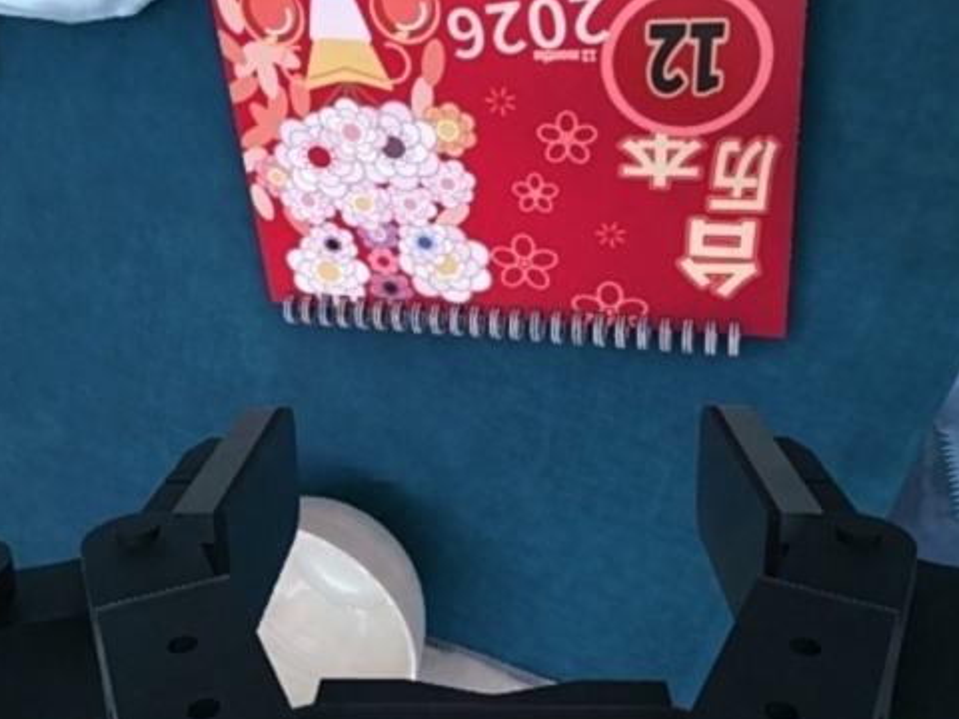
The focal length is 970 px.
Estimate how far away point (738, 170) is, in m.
0.340
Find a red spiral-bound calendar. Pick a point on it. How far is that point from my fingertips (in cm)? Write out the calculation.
Where the fingertips would meet: pixel (496, 465), depth: about 15.3 cm
Red spiral-bound calendar: pixel (394, 10), depth: about 35.3 cm
Ahead = object depth - fingertip depth = 35.3 - 15.3 = 20.0 cm
Right of the fingertips: about -3.1 cm
Down from the fingertips: about -12.5 cm
Total distance = sqrt(ahead^2 + right^2 + down^2) = sqrt(20.0^2 + (-3.1)^2 + (-12.5)^2) = 23.8 cm
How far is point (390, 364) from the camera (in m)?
0.432
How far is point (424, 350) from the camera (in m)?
0.424
